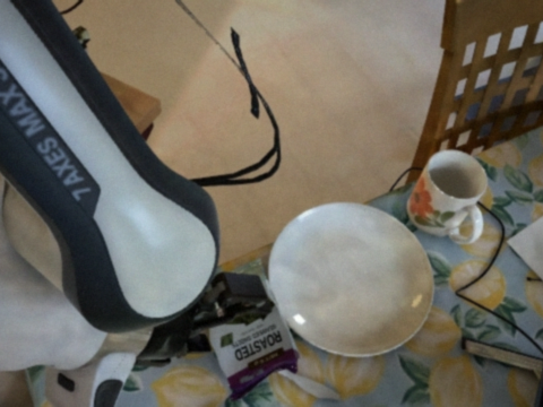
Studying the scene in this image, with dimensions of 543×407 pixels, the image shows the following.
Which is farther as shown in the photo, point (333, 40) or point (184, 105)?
point (333, 40)

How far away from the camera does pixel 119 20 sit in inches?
82.03

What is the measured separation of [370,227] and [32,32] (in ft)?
1.856

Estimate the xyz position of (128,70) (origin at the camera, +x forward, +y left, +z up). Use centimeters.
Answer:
(193.7, 52.5, 48.9)

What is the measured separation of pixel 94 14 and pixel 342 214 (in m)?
1.762

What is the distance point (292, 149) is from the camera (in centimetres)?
178.2

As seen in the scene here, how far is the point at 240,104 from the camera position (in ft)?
6.172

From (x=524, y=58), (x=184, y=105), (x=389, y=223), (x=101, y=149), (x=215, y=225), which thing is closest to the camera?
(x=101, y=149)

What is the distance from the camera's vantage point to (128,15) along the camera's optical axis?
2.106 metres

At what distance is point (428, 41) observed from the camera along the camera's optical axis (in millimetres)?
2149

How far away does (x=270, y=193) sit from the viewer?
5.499ft

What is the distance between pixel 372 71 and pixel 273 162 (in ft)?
2.013

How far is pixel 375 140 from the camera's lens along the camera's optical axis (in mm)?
1828

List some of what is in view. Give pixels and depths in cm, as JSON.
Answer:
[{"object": "long thin bar", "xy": [513, 358], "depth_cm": 63.5}, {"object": "white plate", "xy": [387, 285], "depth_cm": 68.3}, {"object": "white mug", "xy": [455, 192], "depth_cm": 75.2}, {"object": "chair", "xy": [467, 27], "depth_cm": 77.0}]

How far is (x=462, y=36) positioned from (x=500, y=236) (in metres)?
0.309

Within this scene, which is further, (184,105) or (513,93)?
(184,105)

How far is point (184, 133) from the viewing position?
1.790m

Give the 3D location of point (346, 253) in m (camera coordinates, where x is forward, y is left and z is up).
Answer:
(0.706, -0.103, -0.069)
